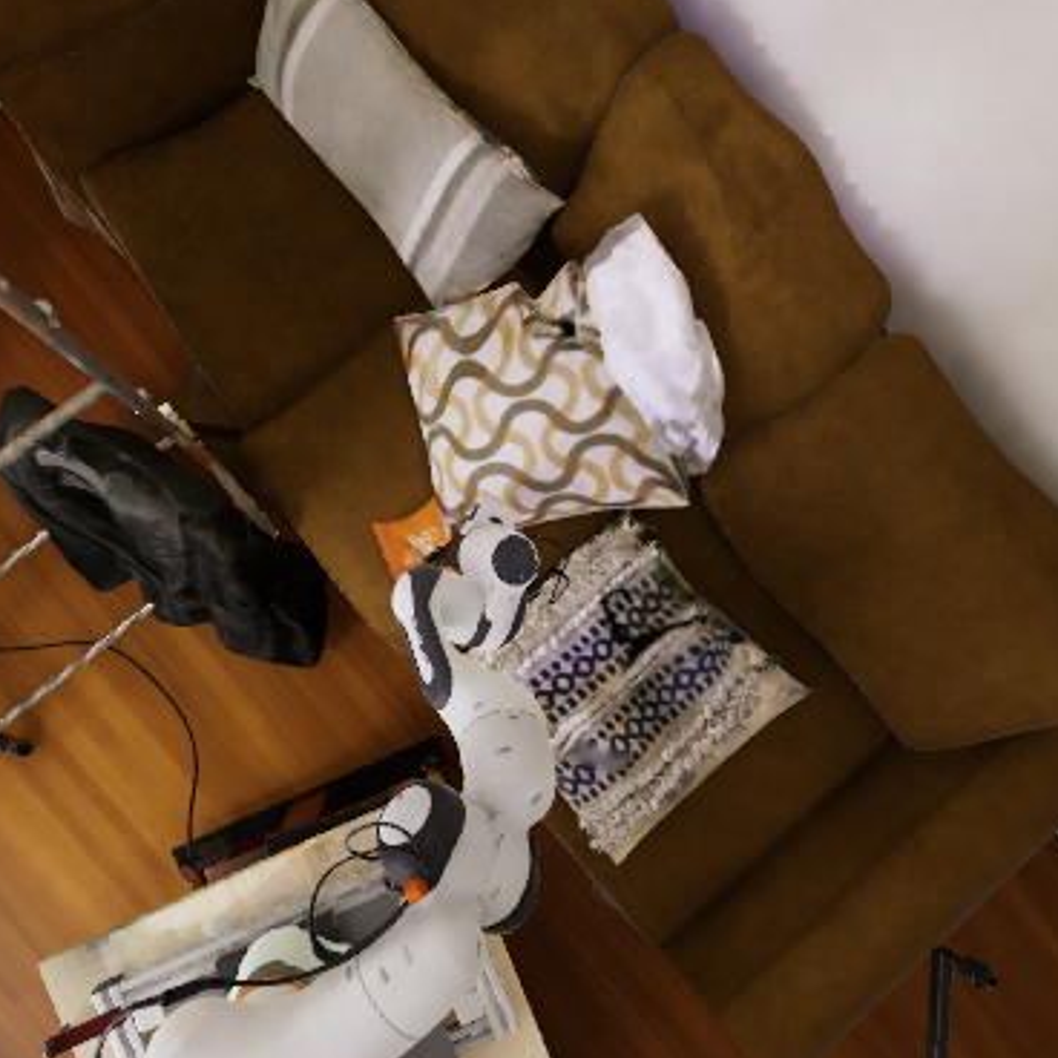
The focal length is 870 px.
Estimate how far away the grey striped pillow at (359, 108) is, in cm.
145.2
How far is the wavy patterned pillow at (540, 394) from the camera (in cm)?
150.4
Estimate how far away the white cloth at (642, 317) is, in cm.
136.3
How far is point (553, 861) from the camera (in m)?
2.082
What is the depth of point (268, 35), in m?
1.483
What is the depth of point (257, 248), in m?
1.579
